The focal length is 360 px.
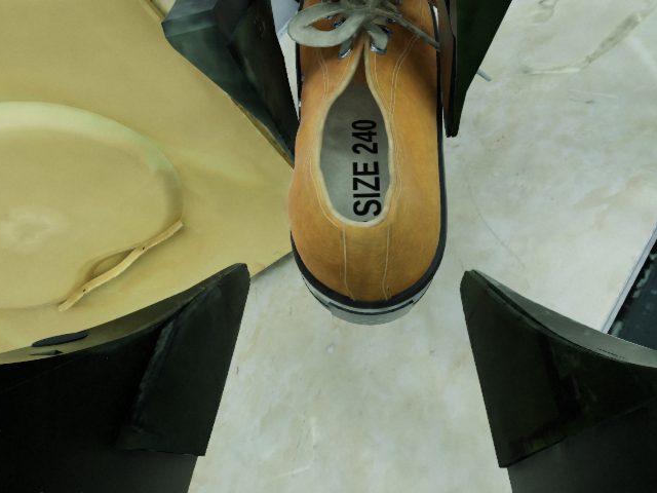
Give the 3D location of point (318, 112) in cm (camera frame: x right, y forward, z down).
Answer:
(-0.3, 13.8, -5.1)

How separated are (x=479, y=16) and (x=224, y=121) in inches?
7.82

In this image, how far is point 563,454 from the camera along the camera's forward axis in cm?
7.8

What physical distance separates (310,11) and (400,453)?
26.1 centimetres

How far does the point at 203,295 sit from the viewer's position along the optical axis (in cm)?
10.9

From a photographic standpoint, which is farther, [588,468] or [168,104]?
[168,104]

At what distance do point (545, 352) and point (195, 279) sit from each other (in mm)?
348

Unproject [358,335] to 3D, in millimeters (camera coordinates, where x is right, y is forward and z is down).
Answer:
(27, 304, 76)

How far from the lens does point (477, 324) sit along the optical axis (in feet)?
0.41

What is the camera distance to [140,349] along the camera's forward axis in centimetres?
8.2

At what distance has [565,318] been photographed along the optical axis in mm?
88

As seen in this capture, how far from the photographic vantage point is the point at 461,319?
26.5cm

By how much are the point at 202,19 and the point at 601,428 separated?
0.16 m

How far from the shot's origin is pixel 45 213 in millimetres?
275

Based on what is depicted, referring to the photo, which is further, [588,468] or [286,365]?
[286,365]

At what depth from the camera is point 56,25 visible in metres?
0.21
